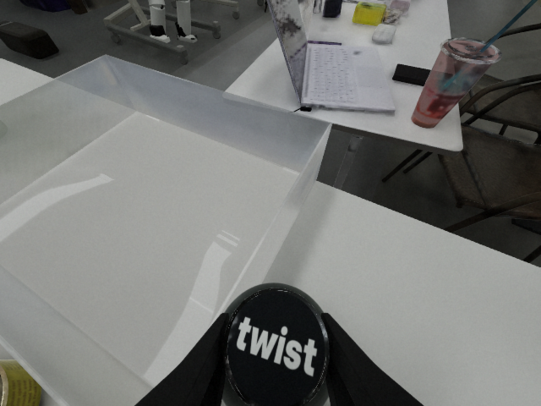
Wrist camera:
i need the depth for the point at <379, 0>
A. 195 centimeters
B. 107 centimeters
B. 107 centimeters
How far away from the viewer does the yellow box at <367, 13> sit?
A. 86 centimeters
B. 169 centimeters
A. 86 centimeters
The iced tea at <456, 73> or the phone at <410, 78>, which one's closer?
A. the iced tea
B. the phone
A. the iced tea
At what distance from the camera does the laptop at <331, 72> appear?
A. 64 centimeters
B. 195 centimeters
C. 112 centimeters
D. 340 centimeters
A. 64 centimeters
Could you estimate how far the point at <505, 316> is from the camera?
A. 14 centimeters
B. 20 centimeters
B. 20 centimeters
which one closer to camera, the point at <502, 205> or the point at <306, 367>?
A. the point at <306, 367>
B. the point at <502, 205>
A. the point at <306, 367>
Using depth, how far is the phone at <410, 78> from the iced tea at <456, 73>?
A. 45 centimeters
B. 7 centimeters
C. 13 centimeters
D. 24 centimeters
D. 24 centimeters
